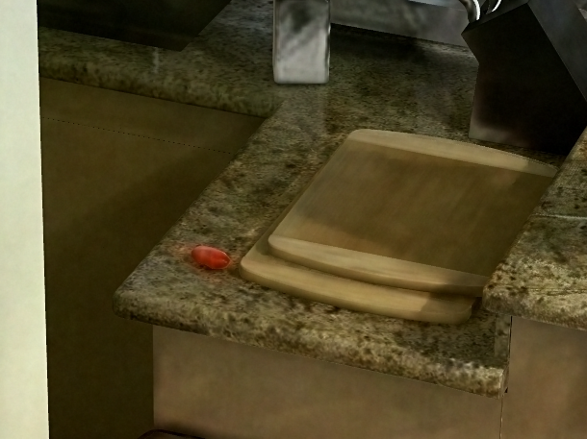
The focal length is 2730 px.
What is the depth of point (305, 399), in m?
3.338
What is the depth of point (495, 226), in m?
3.442
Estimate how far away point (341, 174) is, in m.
3.554
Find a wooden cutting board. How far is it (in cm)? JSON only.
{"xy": [319, 292], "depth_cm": 331.6}
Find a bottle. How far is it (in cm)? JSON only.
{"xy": [309, 29], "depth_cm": 382.1}
